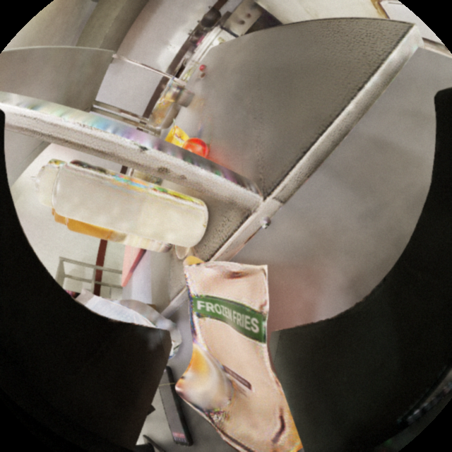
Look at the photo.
Prompt: What left-right and up-down translation of the end effector aligns it with the cream cylindrical container at (87,197), leaving depth alone in inches?
Response: left by 5.7 in and up by 2.8 in

Prompt: What left-right and up-down translation of the end effector aligns it with the black smartphone at (179,416), leaving depth alone in inches?
Response: left by 3.0 in and down by 11.0 in

Prompt: What left-right and up-down translation of the end effector aligns it with pixel (184,230), leaving depth alone in inches?
Response: left by 1.9 in and up by 1.0 in

Prompt: What left-right and up-down translation of the end effector aligns it with pixel (407,102), leaving depth alone in inches?
Response: right by 5.9 in and up by 6.0 in

Prompt: What left-right and up-down translation of the end effector aligns it with pixel (392,123), leaving depth alone in inches?
Response: right by 5.3 in and up by 5.2 in

Prompt: Tell me the along-axis distance from the gripper's tips to the cream cylindrical container at (87,197). In inches, please.
Response: about 3.6 in

Prompt: How much more must the gripper move forward for its fingers to be level with the black smartphone at (179,416) in inches?
Response: about 2.9 in

Prompt: In the approach direction, what's the distance between the fingertips and pixel (392,123) in inches?
Response: about 1.1 in

